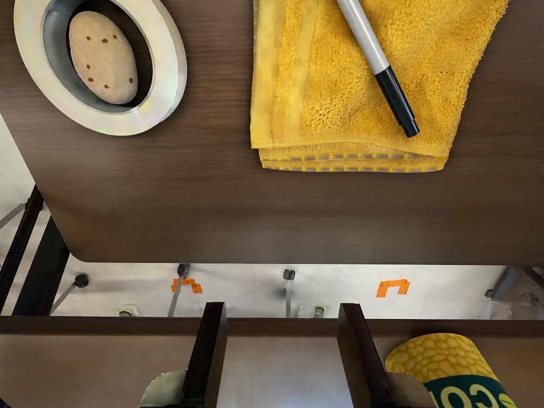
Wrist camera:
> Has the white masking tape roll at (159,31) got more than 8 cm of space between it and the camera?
Yes
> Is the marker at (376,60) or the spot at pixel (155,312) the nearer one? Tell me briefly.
The marker at (376,60), by the look of it.
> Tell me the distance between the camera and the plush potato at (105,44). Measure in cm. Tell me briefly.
That's 18.0 cm.
